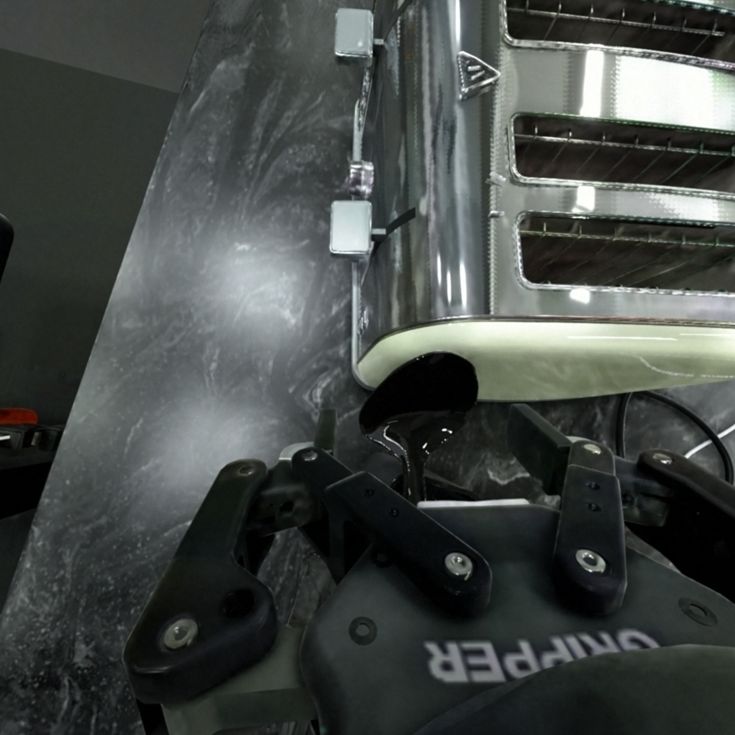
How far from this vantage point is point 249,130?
331mm

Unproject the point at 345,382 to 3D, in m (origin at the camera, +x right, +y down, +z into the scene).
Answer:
(-0.020, 0.013, 0.309)

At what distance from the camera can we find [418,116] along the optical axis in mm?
171

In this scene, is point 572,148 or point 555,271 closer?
point 572,148

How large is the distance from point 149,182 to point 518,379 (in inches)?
14.13

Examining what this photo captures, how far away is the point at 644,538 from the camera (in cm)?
11.1

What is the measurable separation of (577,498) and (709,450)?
1.244 feet

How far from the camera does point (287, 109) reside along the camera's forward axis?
338 millimetres

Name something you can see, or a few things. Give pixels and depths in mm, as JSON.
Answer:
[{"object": "black cord", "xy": [729, 479], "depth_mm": 322}, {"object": "black spoon", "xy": [402, 424], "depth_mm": 188}]

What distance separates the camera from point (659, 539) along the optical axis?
107mm

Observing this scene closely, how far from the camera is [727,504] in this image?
0.089 m

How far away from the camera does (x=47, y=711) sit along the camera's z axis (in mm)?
254

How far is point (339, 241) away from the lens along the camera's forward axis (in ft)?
0.593

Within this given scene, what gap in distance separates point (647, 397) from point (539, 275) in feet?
0.715

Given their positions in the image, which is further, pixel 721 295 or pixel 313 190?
pixel 313 190

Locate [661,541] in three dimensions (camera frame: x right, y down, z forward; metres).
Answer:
(0.088, 0.052, 0.106)

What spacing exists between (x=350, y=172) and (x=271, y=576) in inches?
12.94

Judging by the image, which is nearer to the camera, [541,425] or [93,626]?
[541,425]
